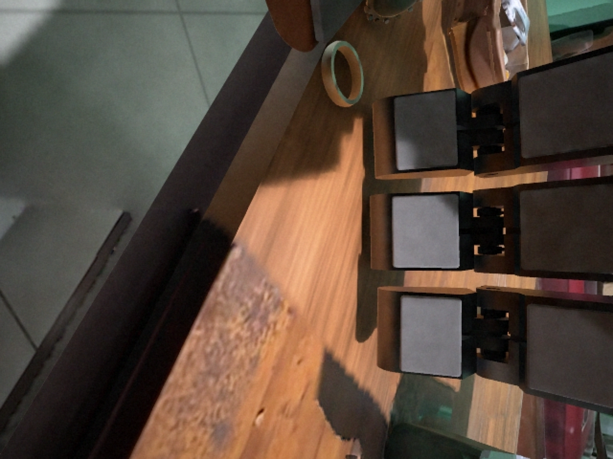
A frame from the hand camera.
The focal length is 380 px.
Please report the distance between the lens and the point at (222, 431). 0.098 meters
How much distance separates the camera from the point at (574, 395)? 0.110 meters
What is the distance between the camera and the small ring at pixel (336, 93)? 0.127 meters
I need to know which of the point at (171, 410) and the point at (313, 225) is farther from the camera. the point at (313, 225)
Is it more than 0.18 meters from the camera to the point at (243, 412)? no
